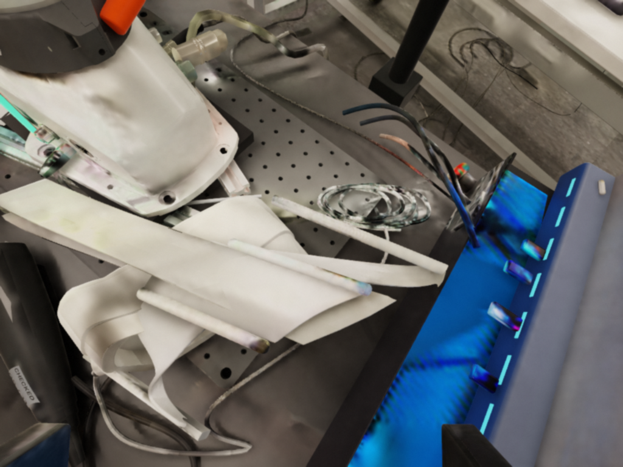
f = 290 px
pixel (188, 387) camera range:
11.6 in
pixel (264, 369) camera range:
11.6 in
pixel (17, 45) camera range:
8.0 in
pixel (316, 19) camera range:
62.6 in
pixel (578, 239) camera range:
10.2 in
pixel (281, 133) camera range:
15.6 in
